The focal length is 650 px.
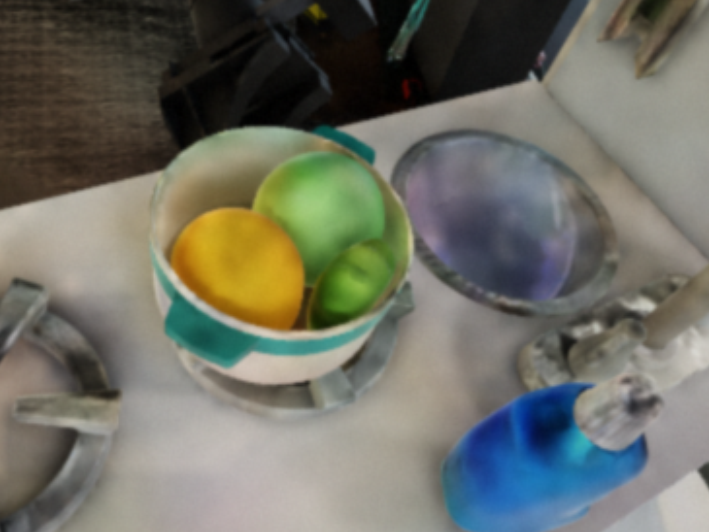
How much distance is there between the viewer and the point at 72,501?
27.7 centimetres

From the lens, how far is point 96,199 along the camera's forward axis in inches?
15.25

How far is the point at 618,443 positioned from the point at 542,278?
0.262 m

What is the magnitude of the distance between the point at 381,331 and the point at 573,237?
0.680 feet

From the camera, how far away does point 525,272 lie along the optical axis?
514 millimetres

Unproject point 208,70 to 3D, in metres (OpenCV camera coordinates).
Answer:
(-0.100, -0.134, 0.447)

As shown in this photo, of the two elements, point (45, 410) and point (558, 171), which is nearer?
point (45, 410)

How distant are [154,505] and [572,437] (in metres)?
0.186

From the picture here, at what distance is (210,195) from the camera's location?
0.352 metres

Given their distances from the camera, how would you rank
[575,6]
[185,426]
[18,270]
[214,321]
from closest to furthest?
[214,321] < [185,426] < [18,270] < [575,6]

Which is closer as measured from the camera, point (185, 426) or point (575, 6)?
point (185, 426)

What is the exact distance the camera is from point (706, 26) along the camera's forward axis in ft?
1.466

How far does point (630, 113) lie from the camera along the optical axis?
50.9 cm

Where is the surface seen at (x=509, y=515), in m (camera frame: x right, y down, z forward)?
(0.068, 0.110, 0.291)

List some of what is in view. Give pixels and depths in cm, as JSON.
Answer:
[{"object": "sink basin", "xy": [513, 257], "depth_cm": 52.4}, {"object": "blue detergent bottle", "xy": [504, 490], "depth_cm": 27.8}]

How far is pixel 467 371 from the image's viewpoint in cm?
38.3

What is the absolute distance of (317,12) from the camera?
3.590ft

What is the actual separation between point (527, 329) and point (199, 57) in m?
0.291
